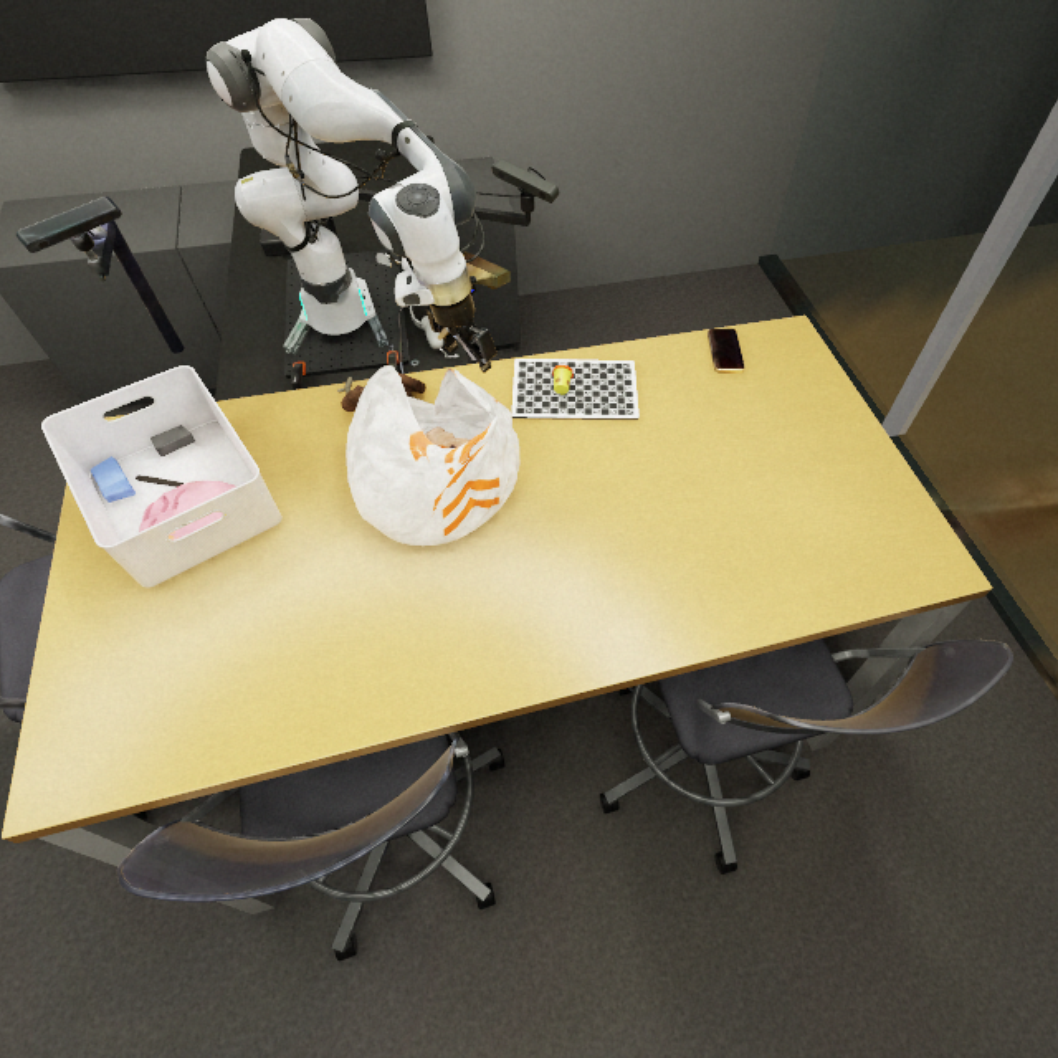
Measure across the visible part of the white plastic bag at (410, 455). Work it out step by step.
Real size ≈ 33.5 cm
Edges: (347, 455), (518, 455)
Apparent size = 518 - 347 = 171 px
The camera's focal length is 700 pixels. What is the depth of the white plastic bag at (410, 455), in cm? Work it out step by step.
Distance = focal length · real size / apparent size = 700 · 33.5 / 171 = 137.1 cm
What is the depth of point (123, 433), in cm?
147.3
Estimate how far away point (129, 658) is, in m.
1.253
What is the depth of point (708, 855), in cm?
205.6
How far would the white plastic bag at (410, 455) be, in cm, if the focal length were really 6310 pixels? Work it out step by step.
Distance = focal length · real size / apparent size = 6310 · 33.5 / 171 = 1236.2 cm
